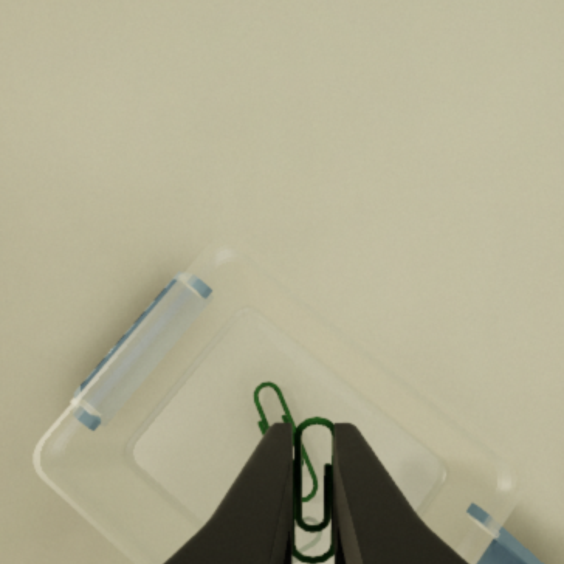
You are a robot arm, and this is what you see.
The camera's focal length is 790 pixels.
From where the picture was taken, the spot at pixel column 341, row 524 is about 101mm away.
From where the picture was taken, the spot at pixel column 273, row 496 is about 93mm away.
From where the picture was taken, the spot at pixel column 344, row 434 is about 113mm away.
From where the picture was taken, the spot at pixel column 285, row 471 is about 100mm away.
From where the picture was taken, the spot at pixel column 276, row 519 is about 87mm away.
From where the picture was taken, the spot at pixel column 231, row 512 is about 89mm away.
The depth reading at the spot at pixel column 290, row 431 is 115mm.
